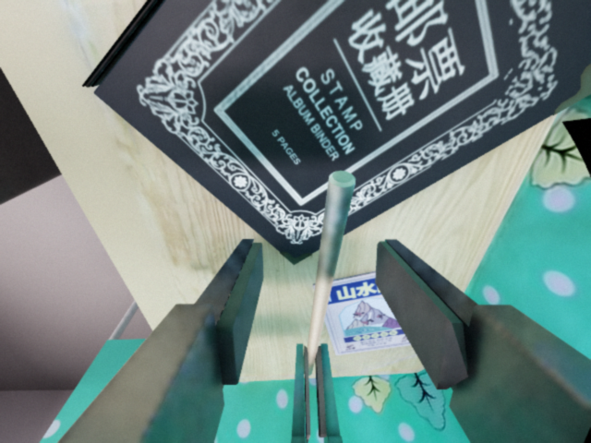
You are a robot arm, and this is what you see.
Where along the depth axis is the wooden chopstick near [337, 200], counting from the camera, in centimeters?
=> About 5.8 cm.
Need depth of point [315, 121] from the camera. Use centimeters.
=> About 20.8 cm.
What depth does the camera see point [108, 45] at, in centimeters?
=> About 20.8 cm.
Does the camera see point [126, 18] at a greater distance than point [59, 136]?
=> No.
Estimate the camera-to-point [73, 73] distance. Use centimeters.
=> About 21.8 cm.
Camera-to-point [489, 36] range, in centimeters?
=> About 18.0 cm.
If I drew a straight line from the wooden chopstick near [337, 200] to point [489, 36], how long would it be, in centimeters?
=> About 22.3 cm.
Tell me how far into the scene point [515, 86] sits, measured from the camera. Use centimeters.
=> About 20.2 cm.
